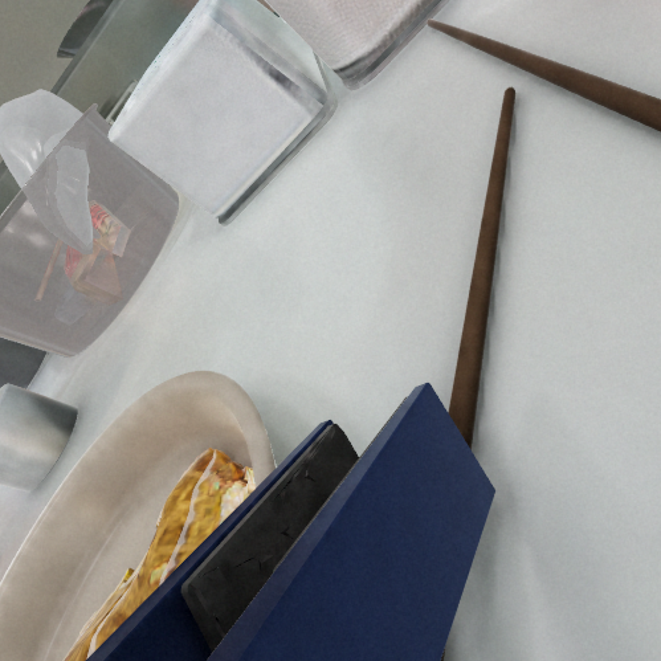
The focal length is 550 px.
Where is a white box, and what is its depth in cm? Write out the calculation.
Position in the image: (266, 76)
Edges: (160, 52), (295, 155)
Size in pixels = √((295 − 160)² + (155 − 52)²) = 170 px
True size ≈ 10.3 cm
Depth = focal length × true size ÷ size in pixels = 550 × 10.3 ÷ 170 = 33.3 cm
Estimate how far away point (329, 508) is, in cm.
8.3
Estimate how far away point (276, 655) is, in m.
0.062
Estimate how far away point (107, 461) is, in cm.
23.9
